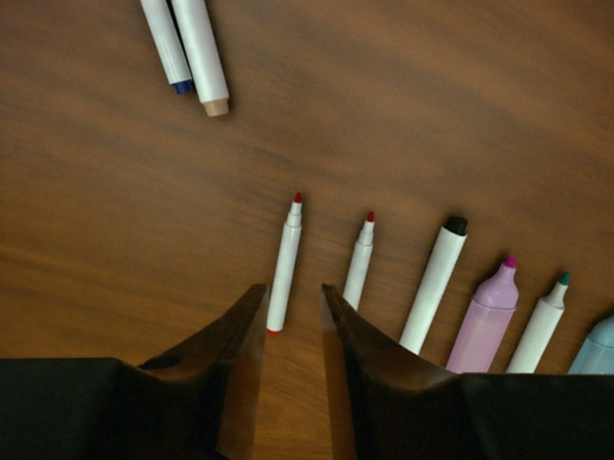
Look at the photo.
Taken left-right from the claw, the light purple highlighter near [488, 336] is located 110 millimeters to the right.
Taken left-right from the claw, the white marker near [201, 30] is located 37 millimeters to the left.
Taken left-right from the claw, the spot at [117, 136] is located 86 millimeters to the left.
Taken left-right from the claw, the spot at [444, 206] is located 79 millimeters to the right.
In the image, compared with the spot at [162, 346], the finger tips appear higher.
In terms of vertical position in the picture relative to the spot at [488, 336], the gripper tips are further up.
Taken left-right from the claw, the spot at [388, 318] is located 55 millimeters to the right.
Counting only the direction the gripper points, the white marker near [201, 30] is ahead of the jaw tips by 81 millimeters.
